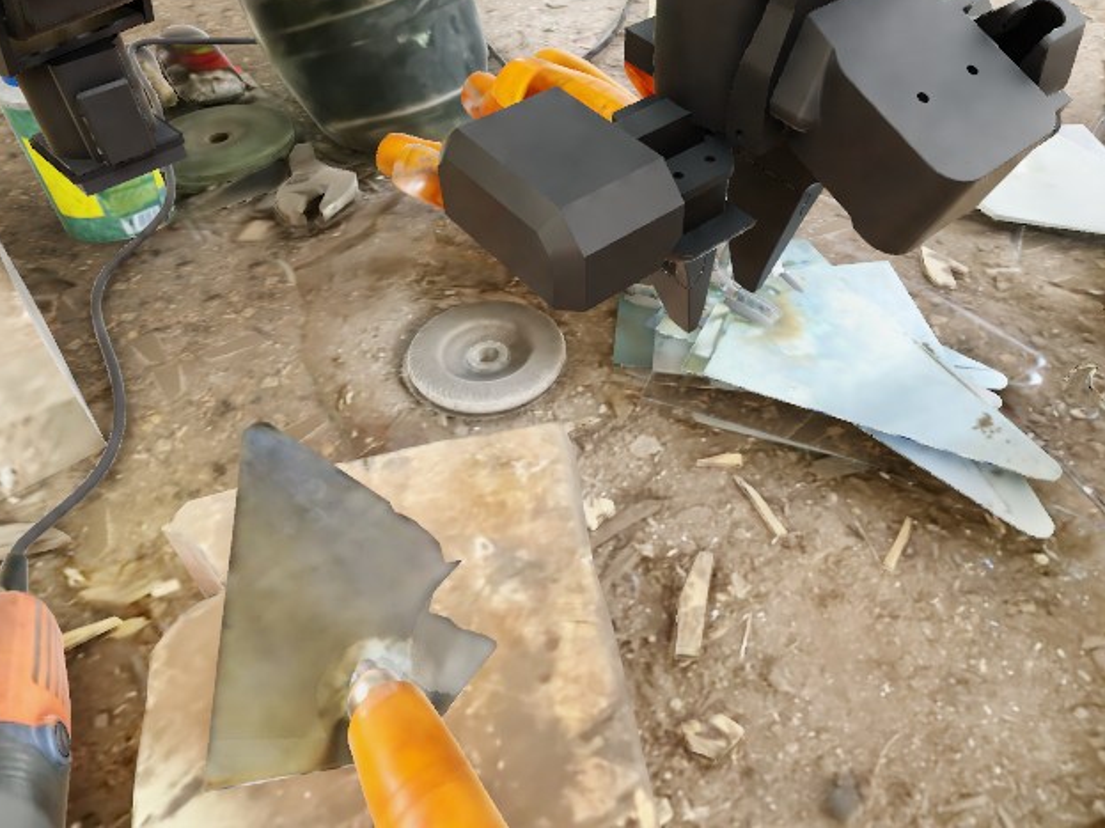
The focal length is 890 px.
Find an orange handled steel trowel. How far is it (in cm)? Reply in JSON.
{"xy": [344, 653], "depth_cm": 34.3}
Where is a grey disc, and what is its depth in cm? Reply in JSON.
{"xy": [462, 346], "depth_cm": 55.4}
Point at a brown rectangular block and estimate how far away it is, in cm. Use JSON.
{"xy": [524, 499], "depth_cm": 39.2}
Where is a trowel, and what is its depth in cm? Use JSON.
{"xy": [800, 366], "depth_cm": 48.7}
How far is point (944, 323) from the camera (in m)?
0.56
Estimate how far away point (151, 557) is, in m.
0.47
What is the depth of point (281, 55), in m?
0.71
